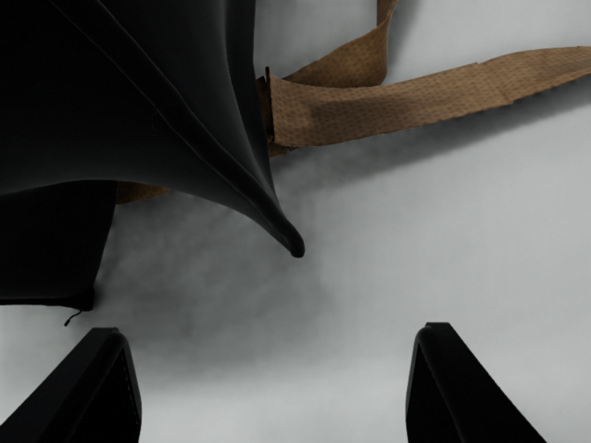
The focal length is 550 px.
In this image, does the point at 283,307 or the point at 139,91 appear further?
the point at 283,307

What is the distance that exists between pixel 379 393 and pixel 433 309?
31 mm

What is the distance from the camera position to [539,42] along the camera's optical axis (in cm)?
20.3

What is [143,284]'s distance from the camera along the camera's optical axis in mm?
191

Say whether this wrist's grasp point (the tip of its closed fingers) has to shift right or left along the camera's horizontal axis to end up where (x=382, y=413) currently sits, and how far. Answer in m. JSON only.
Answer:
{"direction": "right", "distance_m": 0.030}

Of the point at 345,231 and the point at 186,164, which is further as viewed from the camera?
the point at 345,231

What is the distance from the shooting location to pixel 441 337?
83 mm

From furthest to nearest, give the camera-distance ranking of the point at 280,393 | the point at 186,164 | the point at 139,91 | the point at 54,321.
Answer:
1. the point at 54,321
2. the point at 280,393
3. the point at 186,164
4. the point at 139,91

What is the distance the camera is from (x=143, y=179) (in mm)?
117

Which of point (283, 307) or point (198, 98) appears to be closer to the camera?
point (198, 98)

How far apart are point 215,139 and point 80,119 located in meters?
0.021

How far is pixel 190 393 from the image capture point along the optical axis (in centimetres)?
17.3

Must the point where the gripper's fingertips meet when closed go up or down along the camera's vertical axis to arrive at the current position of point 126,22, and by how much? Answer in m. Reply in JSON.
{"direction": "up", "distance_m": 0.051}

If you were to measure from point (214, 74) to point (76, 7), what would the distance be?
43 mm

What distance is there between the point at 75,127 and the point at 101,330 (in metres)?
0.032

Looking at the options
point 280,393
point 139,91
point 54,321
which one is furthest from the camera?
point 54,321

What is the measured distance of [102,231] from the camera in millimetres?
178

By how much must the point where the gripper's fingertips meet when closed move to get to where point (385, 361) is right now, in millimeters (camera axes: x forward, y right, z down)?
(72, 32, 16)

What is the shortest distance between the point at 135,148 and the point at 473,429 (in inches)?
2.65

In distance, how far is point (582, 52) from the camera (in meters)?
0.190

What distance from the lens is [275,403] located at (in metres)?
0.167

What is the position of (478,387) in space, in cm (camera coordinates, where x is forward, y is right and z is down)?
(7.2, 2.4, 2.2)

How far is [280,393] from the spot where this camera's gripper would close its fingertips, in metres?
0.078

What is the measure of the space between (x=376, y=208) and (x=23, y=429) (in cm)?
13.9

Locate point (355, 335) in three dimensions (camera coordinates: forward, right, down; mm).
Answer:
(172, 19, 36)

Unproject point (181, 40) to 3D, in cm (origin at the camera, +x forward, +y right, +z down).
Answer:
(8.4, -1.8, -2.8)

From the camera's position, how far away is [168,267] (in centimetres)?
19.2
